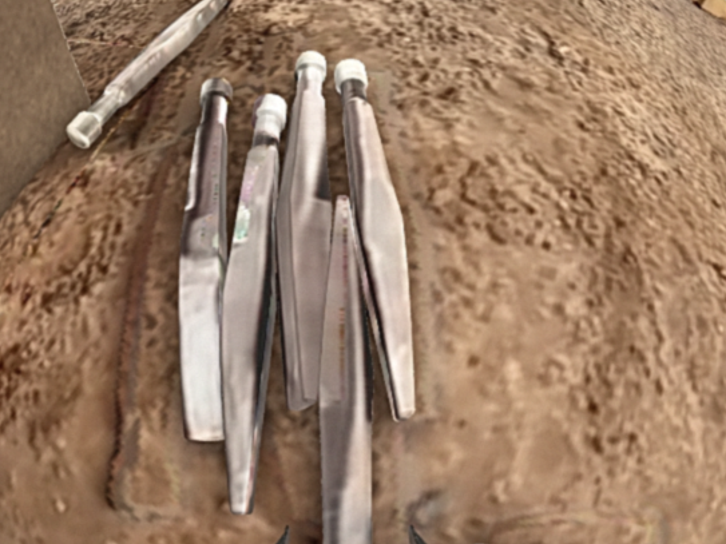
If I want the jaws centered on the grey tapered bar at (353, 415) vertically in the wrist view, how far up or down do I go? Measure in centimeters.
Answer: 2.3 cm up
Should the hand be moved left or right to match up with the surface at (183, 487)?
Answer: left
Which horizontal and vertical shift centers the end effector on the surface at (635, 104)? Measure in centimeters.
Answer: 22.5 cm right, then 17.7 cm up
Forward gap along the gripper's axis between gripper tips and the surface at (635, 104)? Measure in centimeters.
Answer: 17.6 cm
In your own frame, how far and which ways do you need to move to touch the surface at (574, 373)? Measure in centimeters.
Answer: 9.8 cm right, then 2.4 cm up, then 5.9 cm forward
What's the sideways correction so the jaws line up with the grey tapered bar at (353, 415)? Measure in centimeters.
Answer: 0.2 cm right
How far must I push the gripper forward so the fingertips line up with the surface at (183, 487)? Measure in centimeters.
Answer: 3.2 cm
